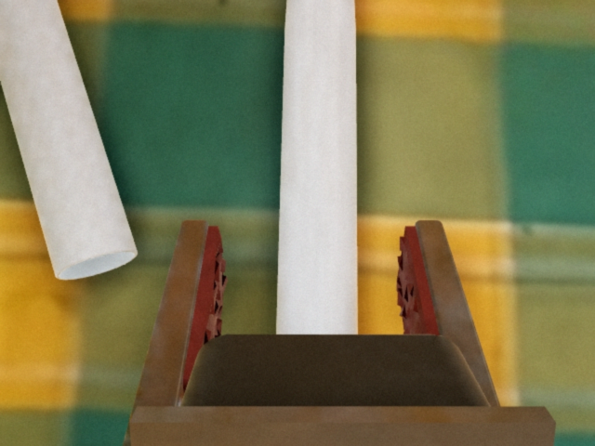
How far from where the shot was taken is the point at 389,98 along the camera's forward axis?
0.548ft

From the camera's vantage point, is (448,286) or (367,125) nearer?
(448,286)

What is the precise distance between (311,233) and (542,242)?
5.8 centimetres

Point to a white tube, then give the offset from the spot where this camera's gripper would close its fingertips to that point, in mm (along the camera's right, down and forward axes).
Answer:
(317, 246), offset (1, -2, 1)

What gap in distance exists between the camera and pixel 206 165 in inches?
6.42

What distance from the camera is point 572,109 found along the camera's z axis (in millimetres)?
167

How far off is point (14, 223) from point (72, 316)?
0.03 m

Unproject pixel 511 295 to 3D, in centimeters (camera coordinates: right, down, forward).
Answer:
(5.0, 1.7, 15.8)

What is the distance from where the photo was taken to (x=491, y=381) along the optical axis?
4.11 inches

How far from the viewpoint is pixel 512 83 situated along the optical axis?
0.17 meters

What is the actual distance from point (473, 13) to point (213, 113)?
7.1cm

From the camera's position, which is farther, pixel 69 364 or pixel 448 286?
pixel 69 364

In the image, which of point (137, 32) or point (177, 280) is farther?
point (137, 32)

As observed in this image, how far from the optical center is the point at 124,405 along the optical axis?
0.15 metres

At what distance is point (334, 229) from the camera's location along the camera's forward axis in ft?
0.47

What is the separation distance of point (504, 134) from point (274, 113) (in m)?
0.06

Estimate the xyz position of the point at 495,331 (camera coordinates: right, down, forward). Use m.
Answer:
(0.046, 0.025, 0.156)

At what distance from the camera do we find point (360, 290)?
15.8 centimetres
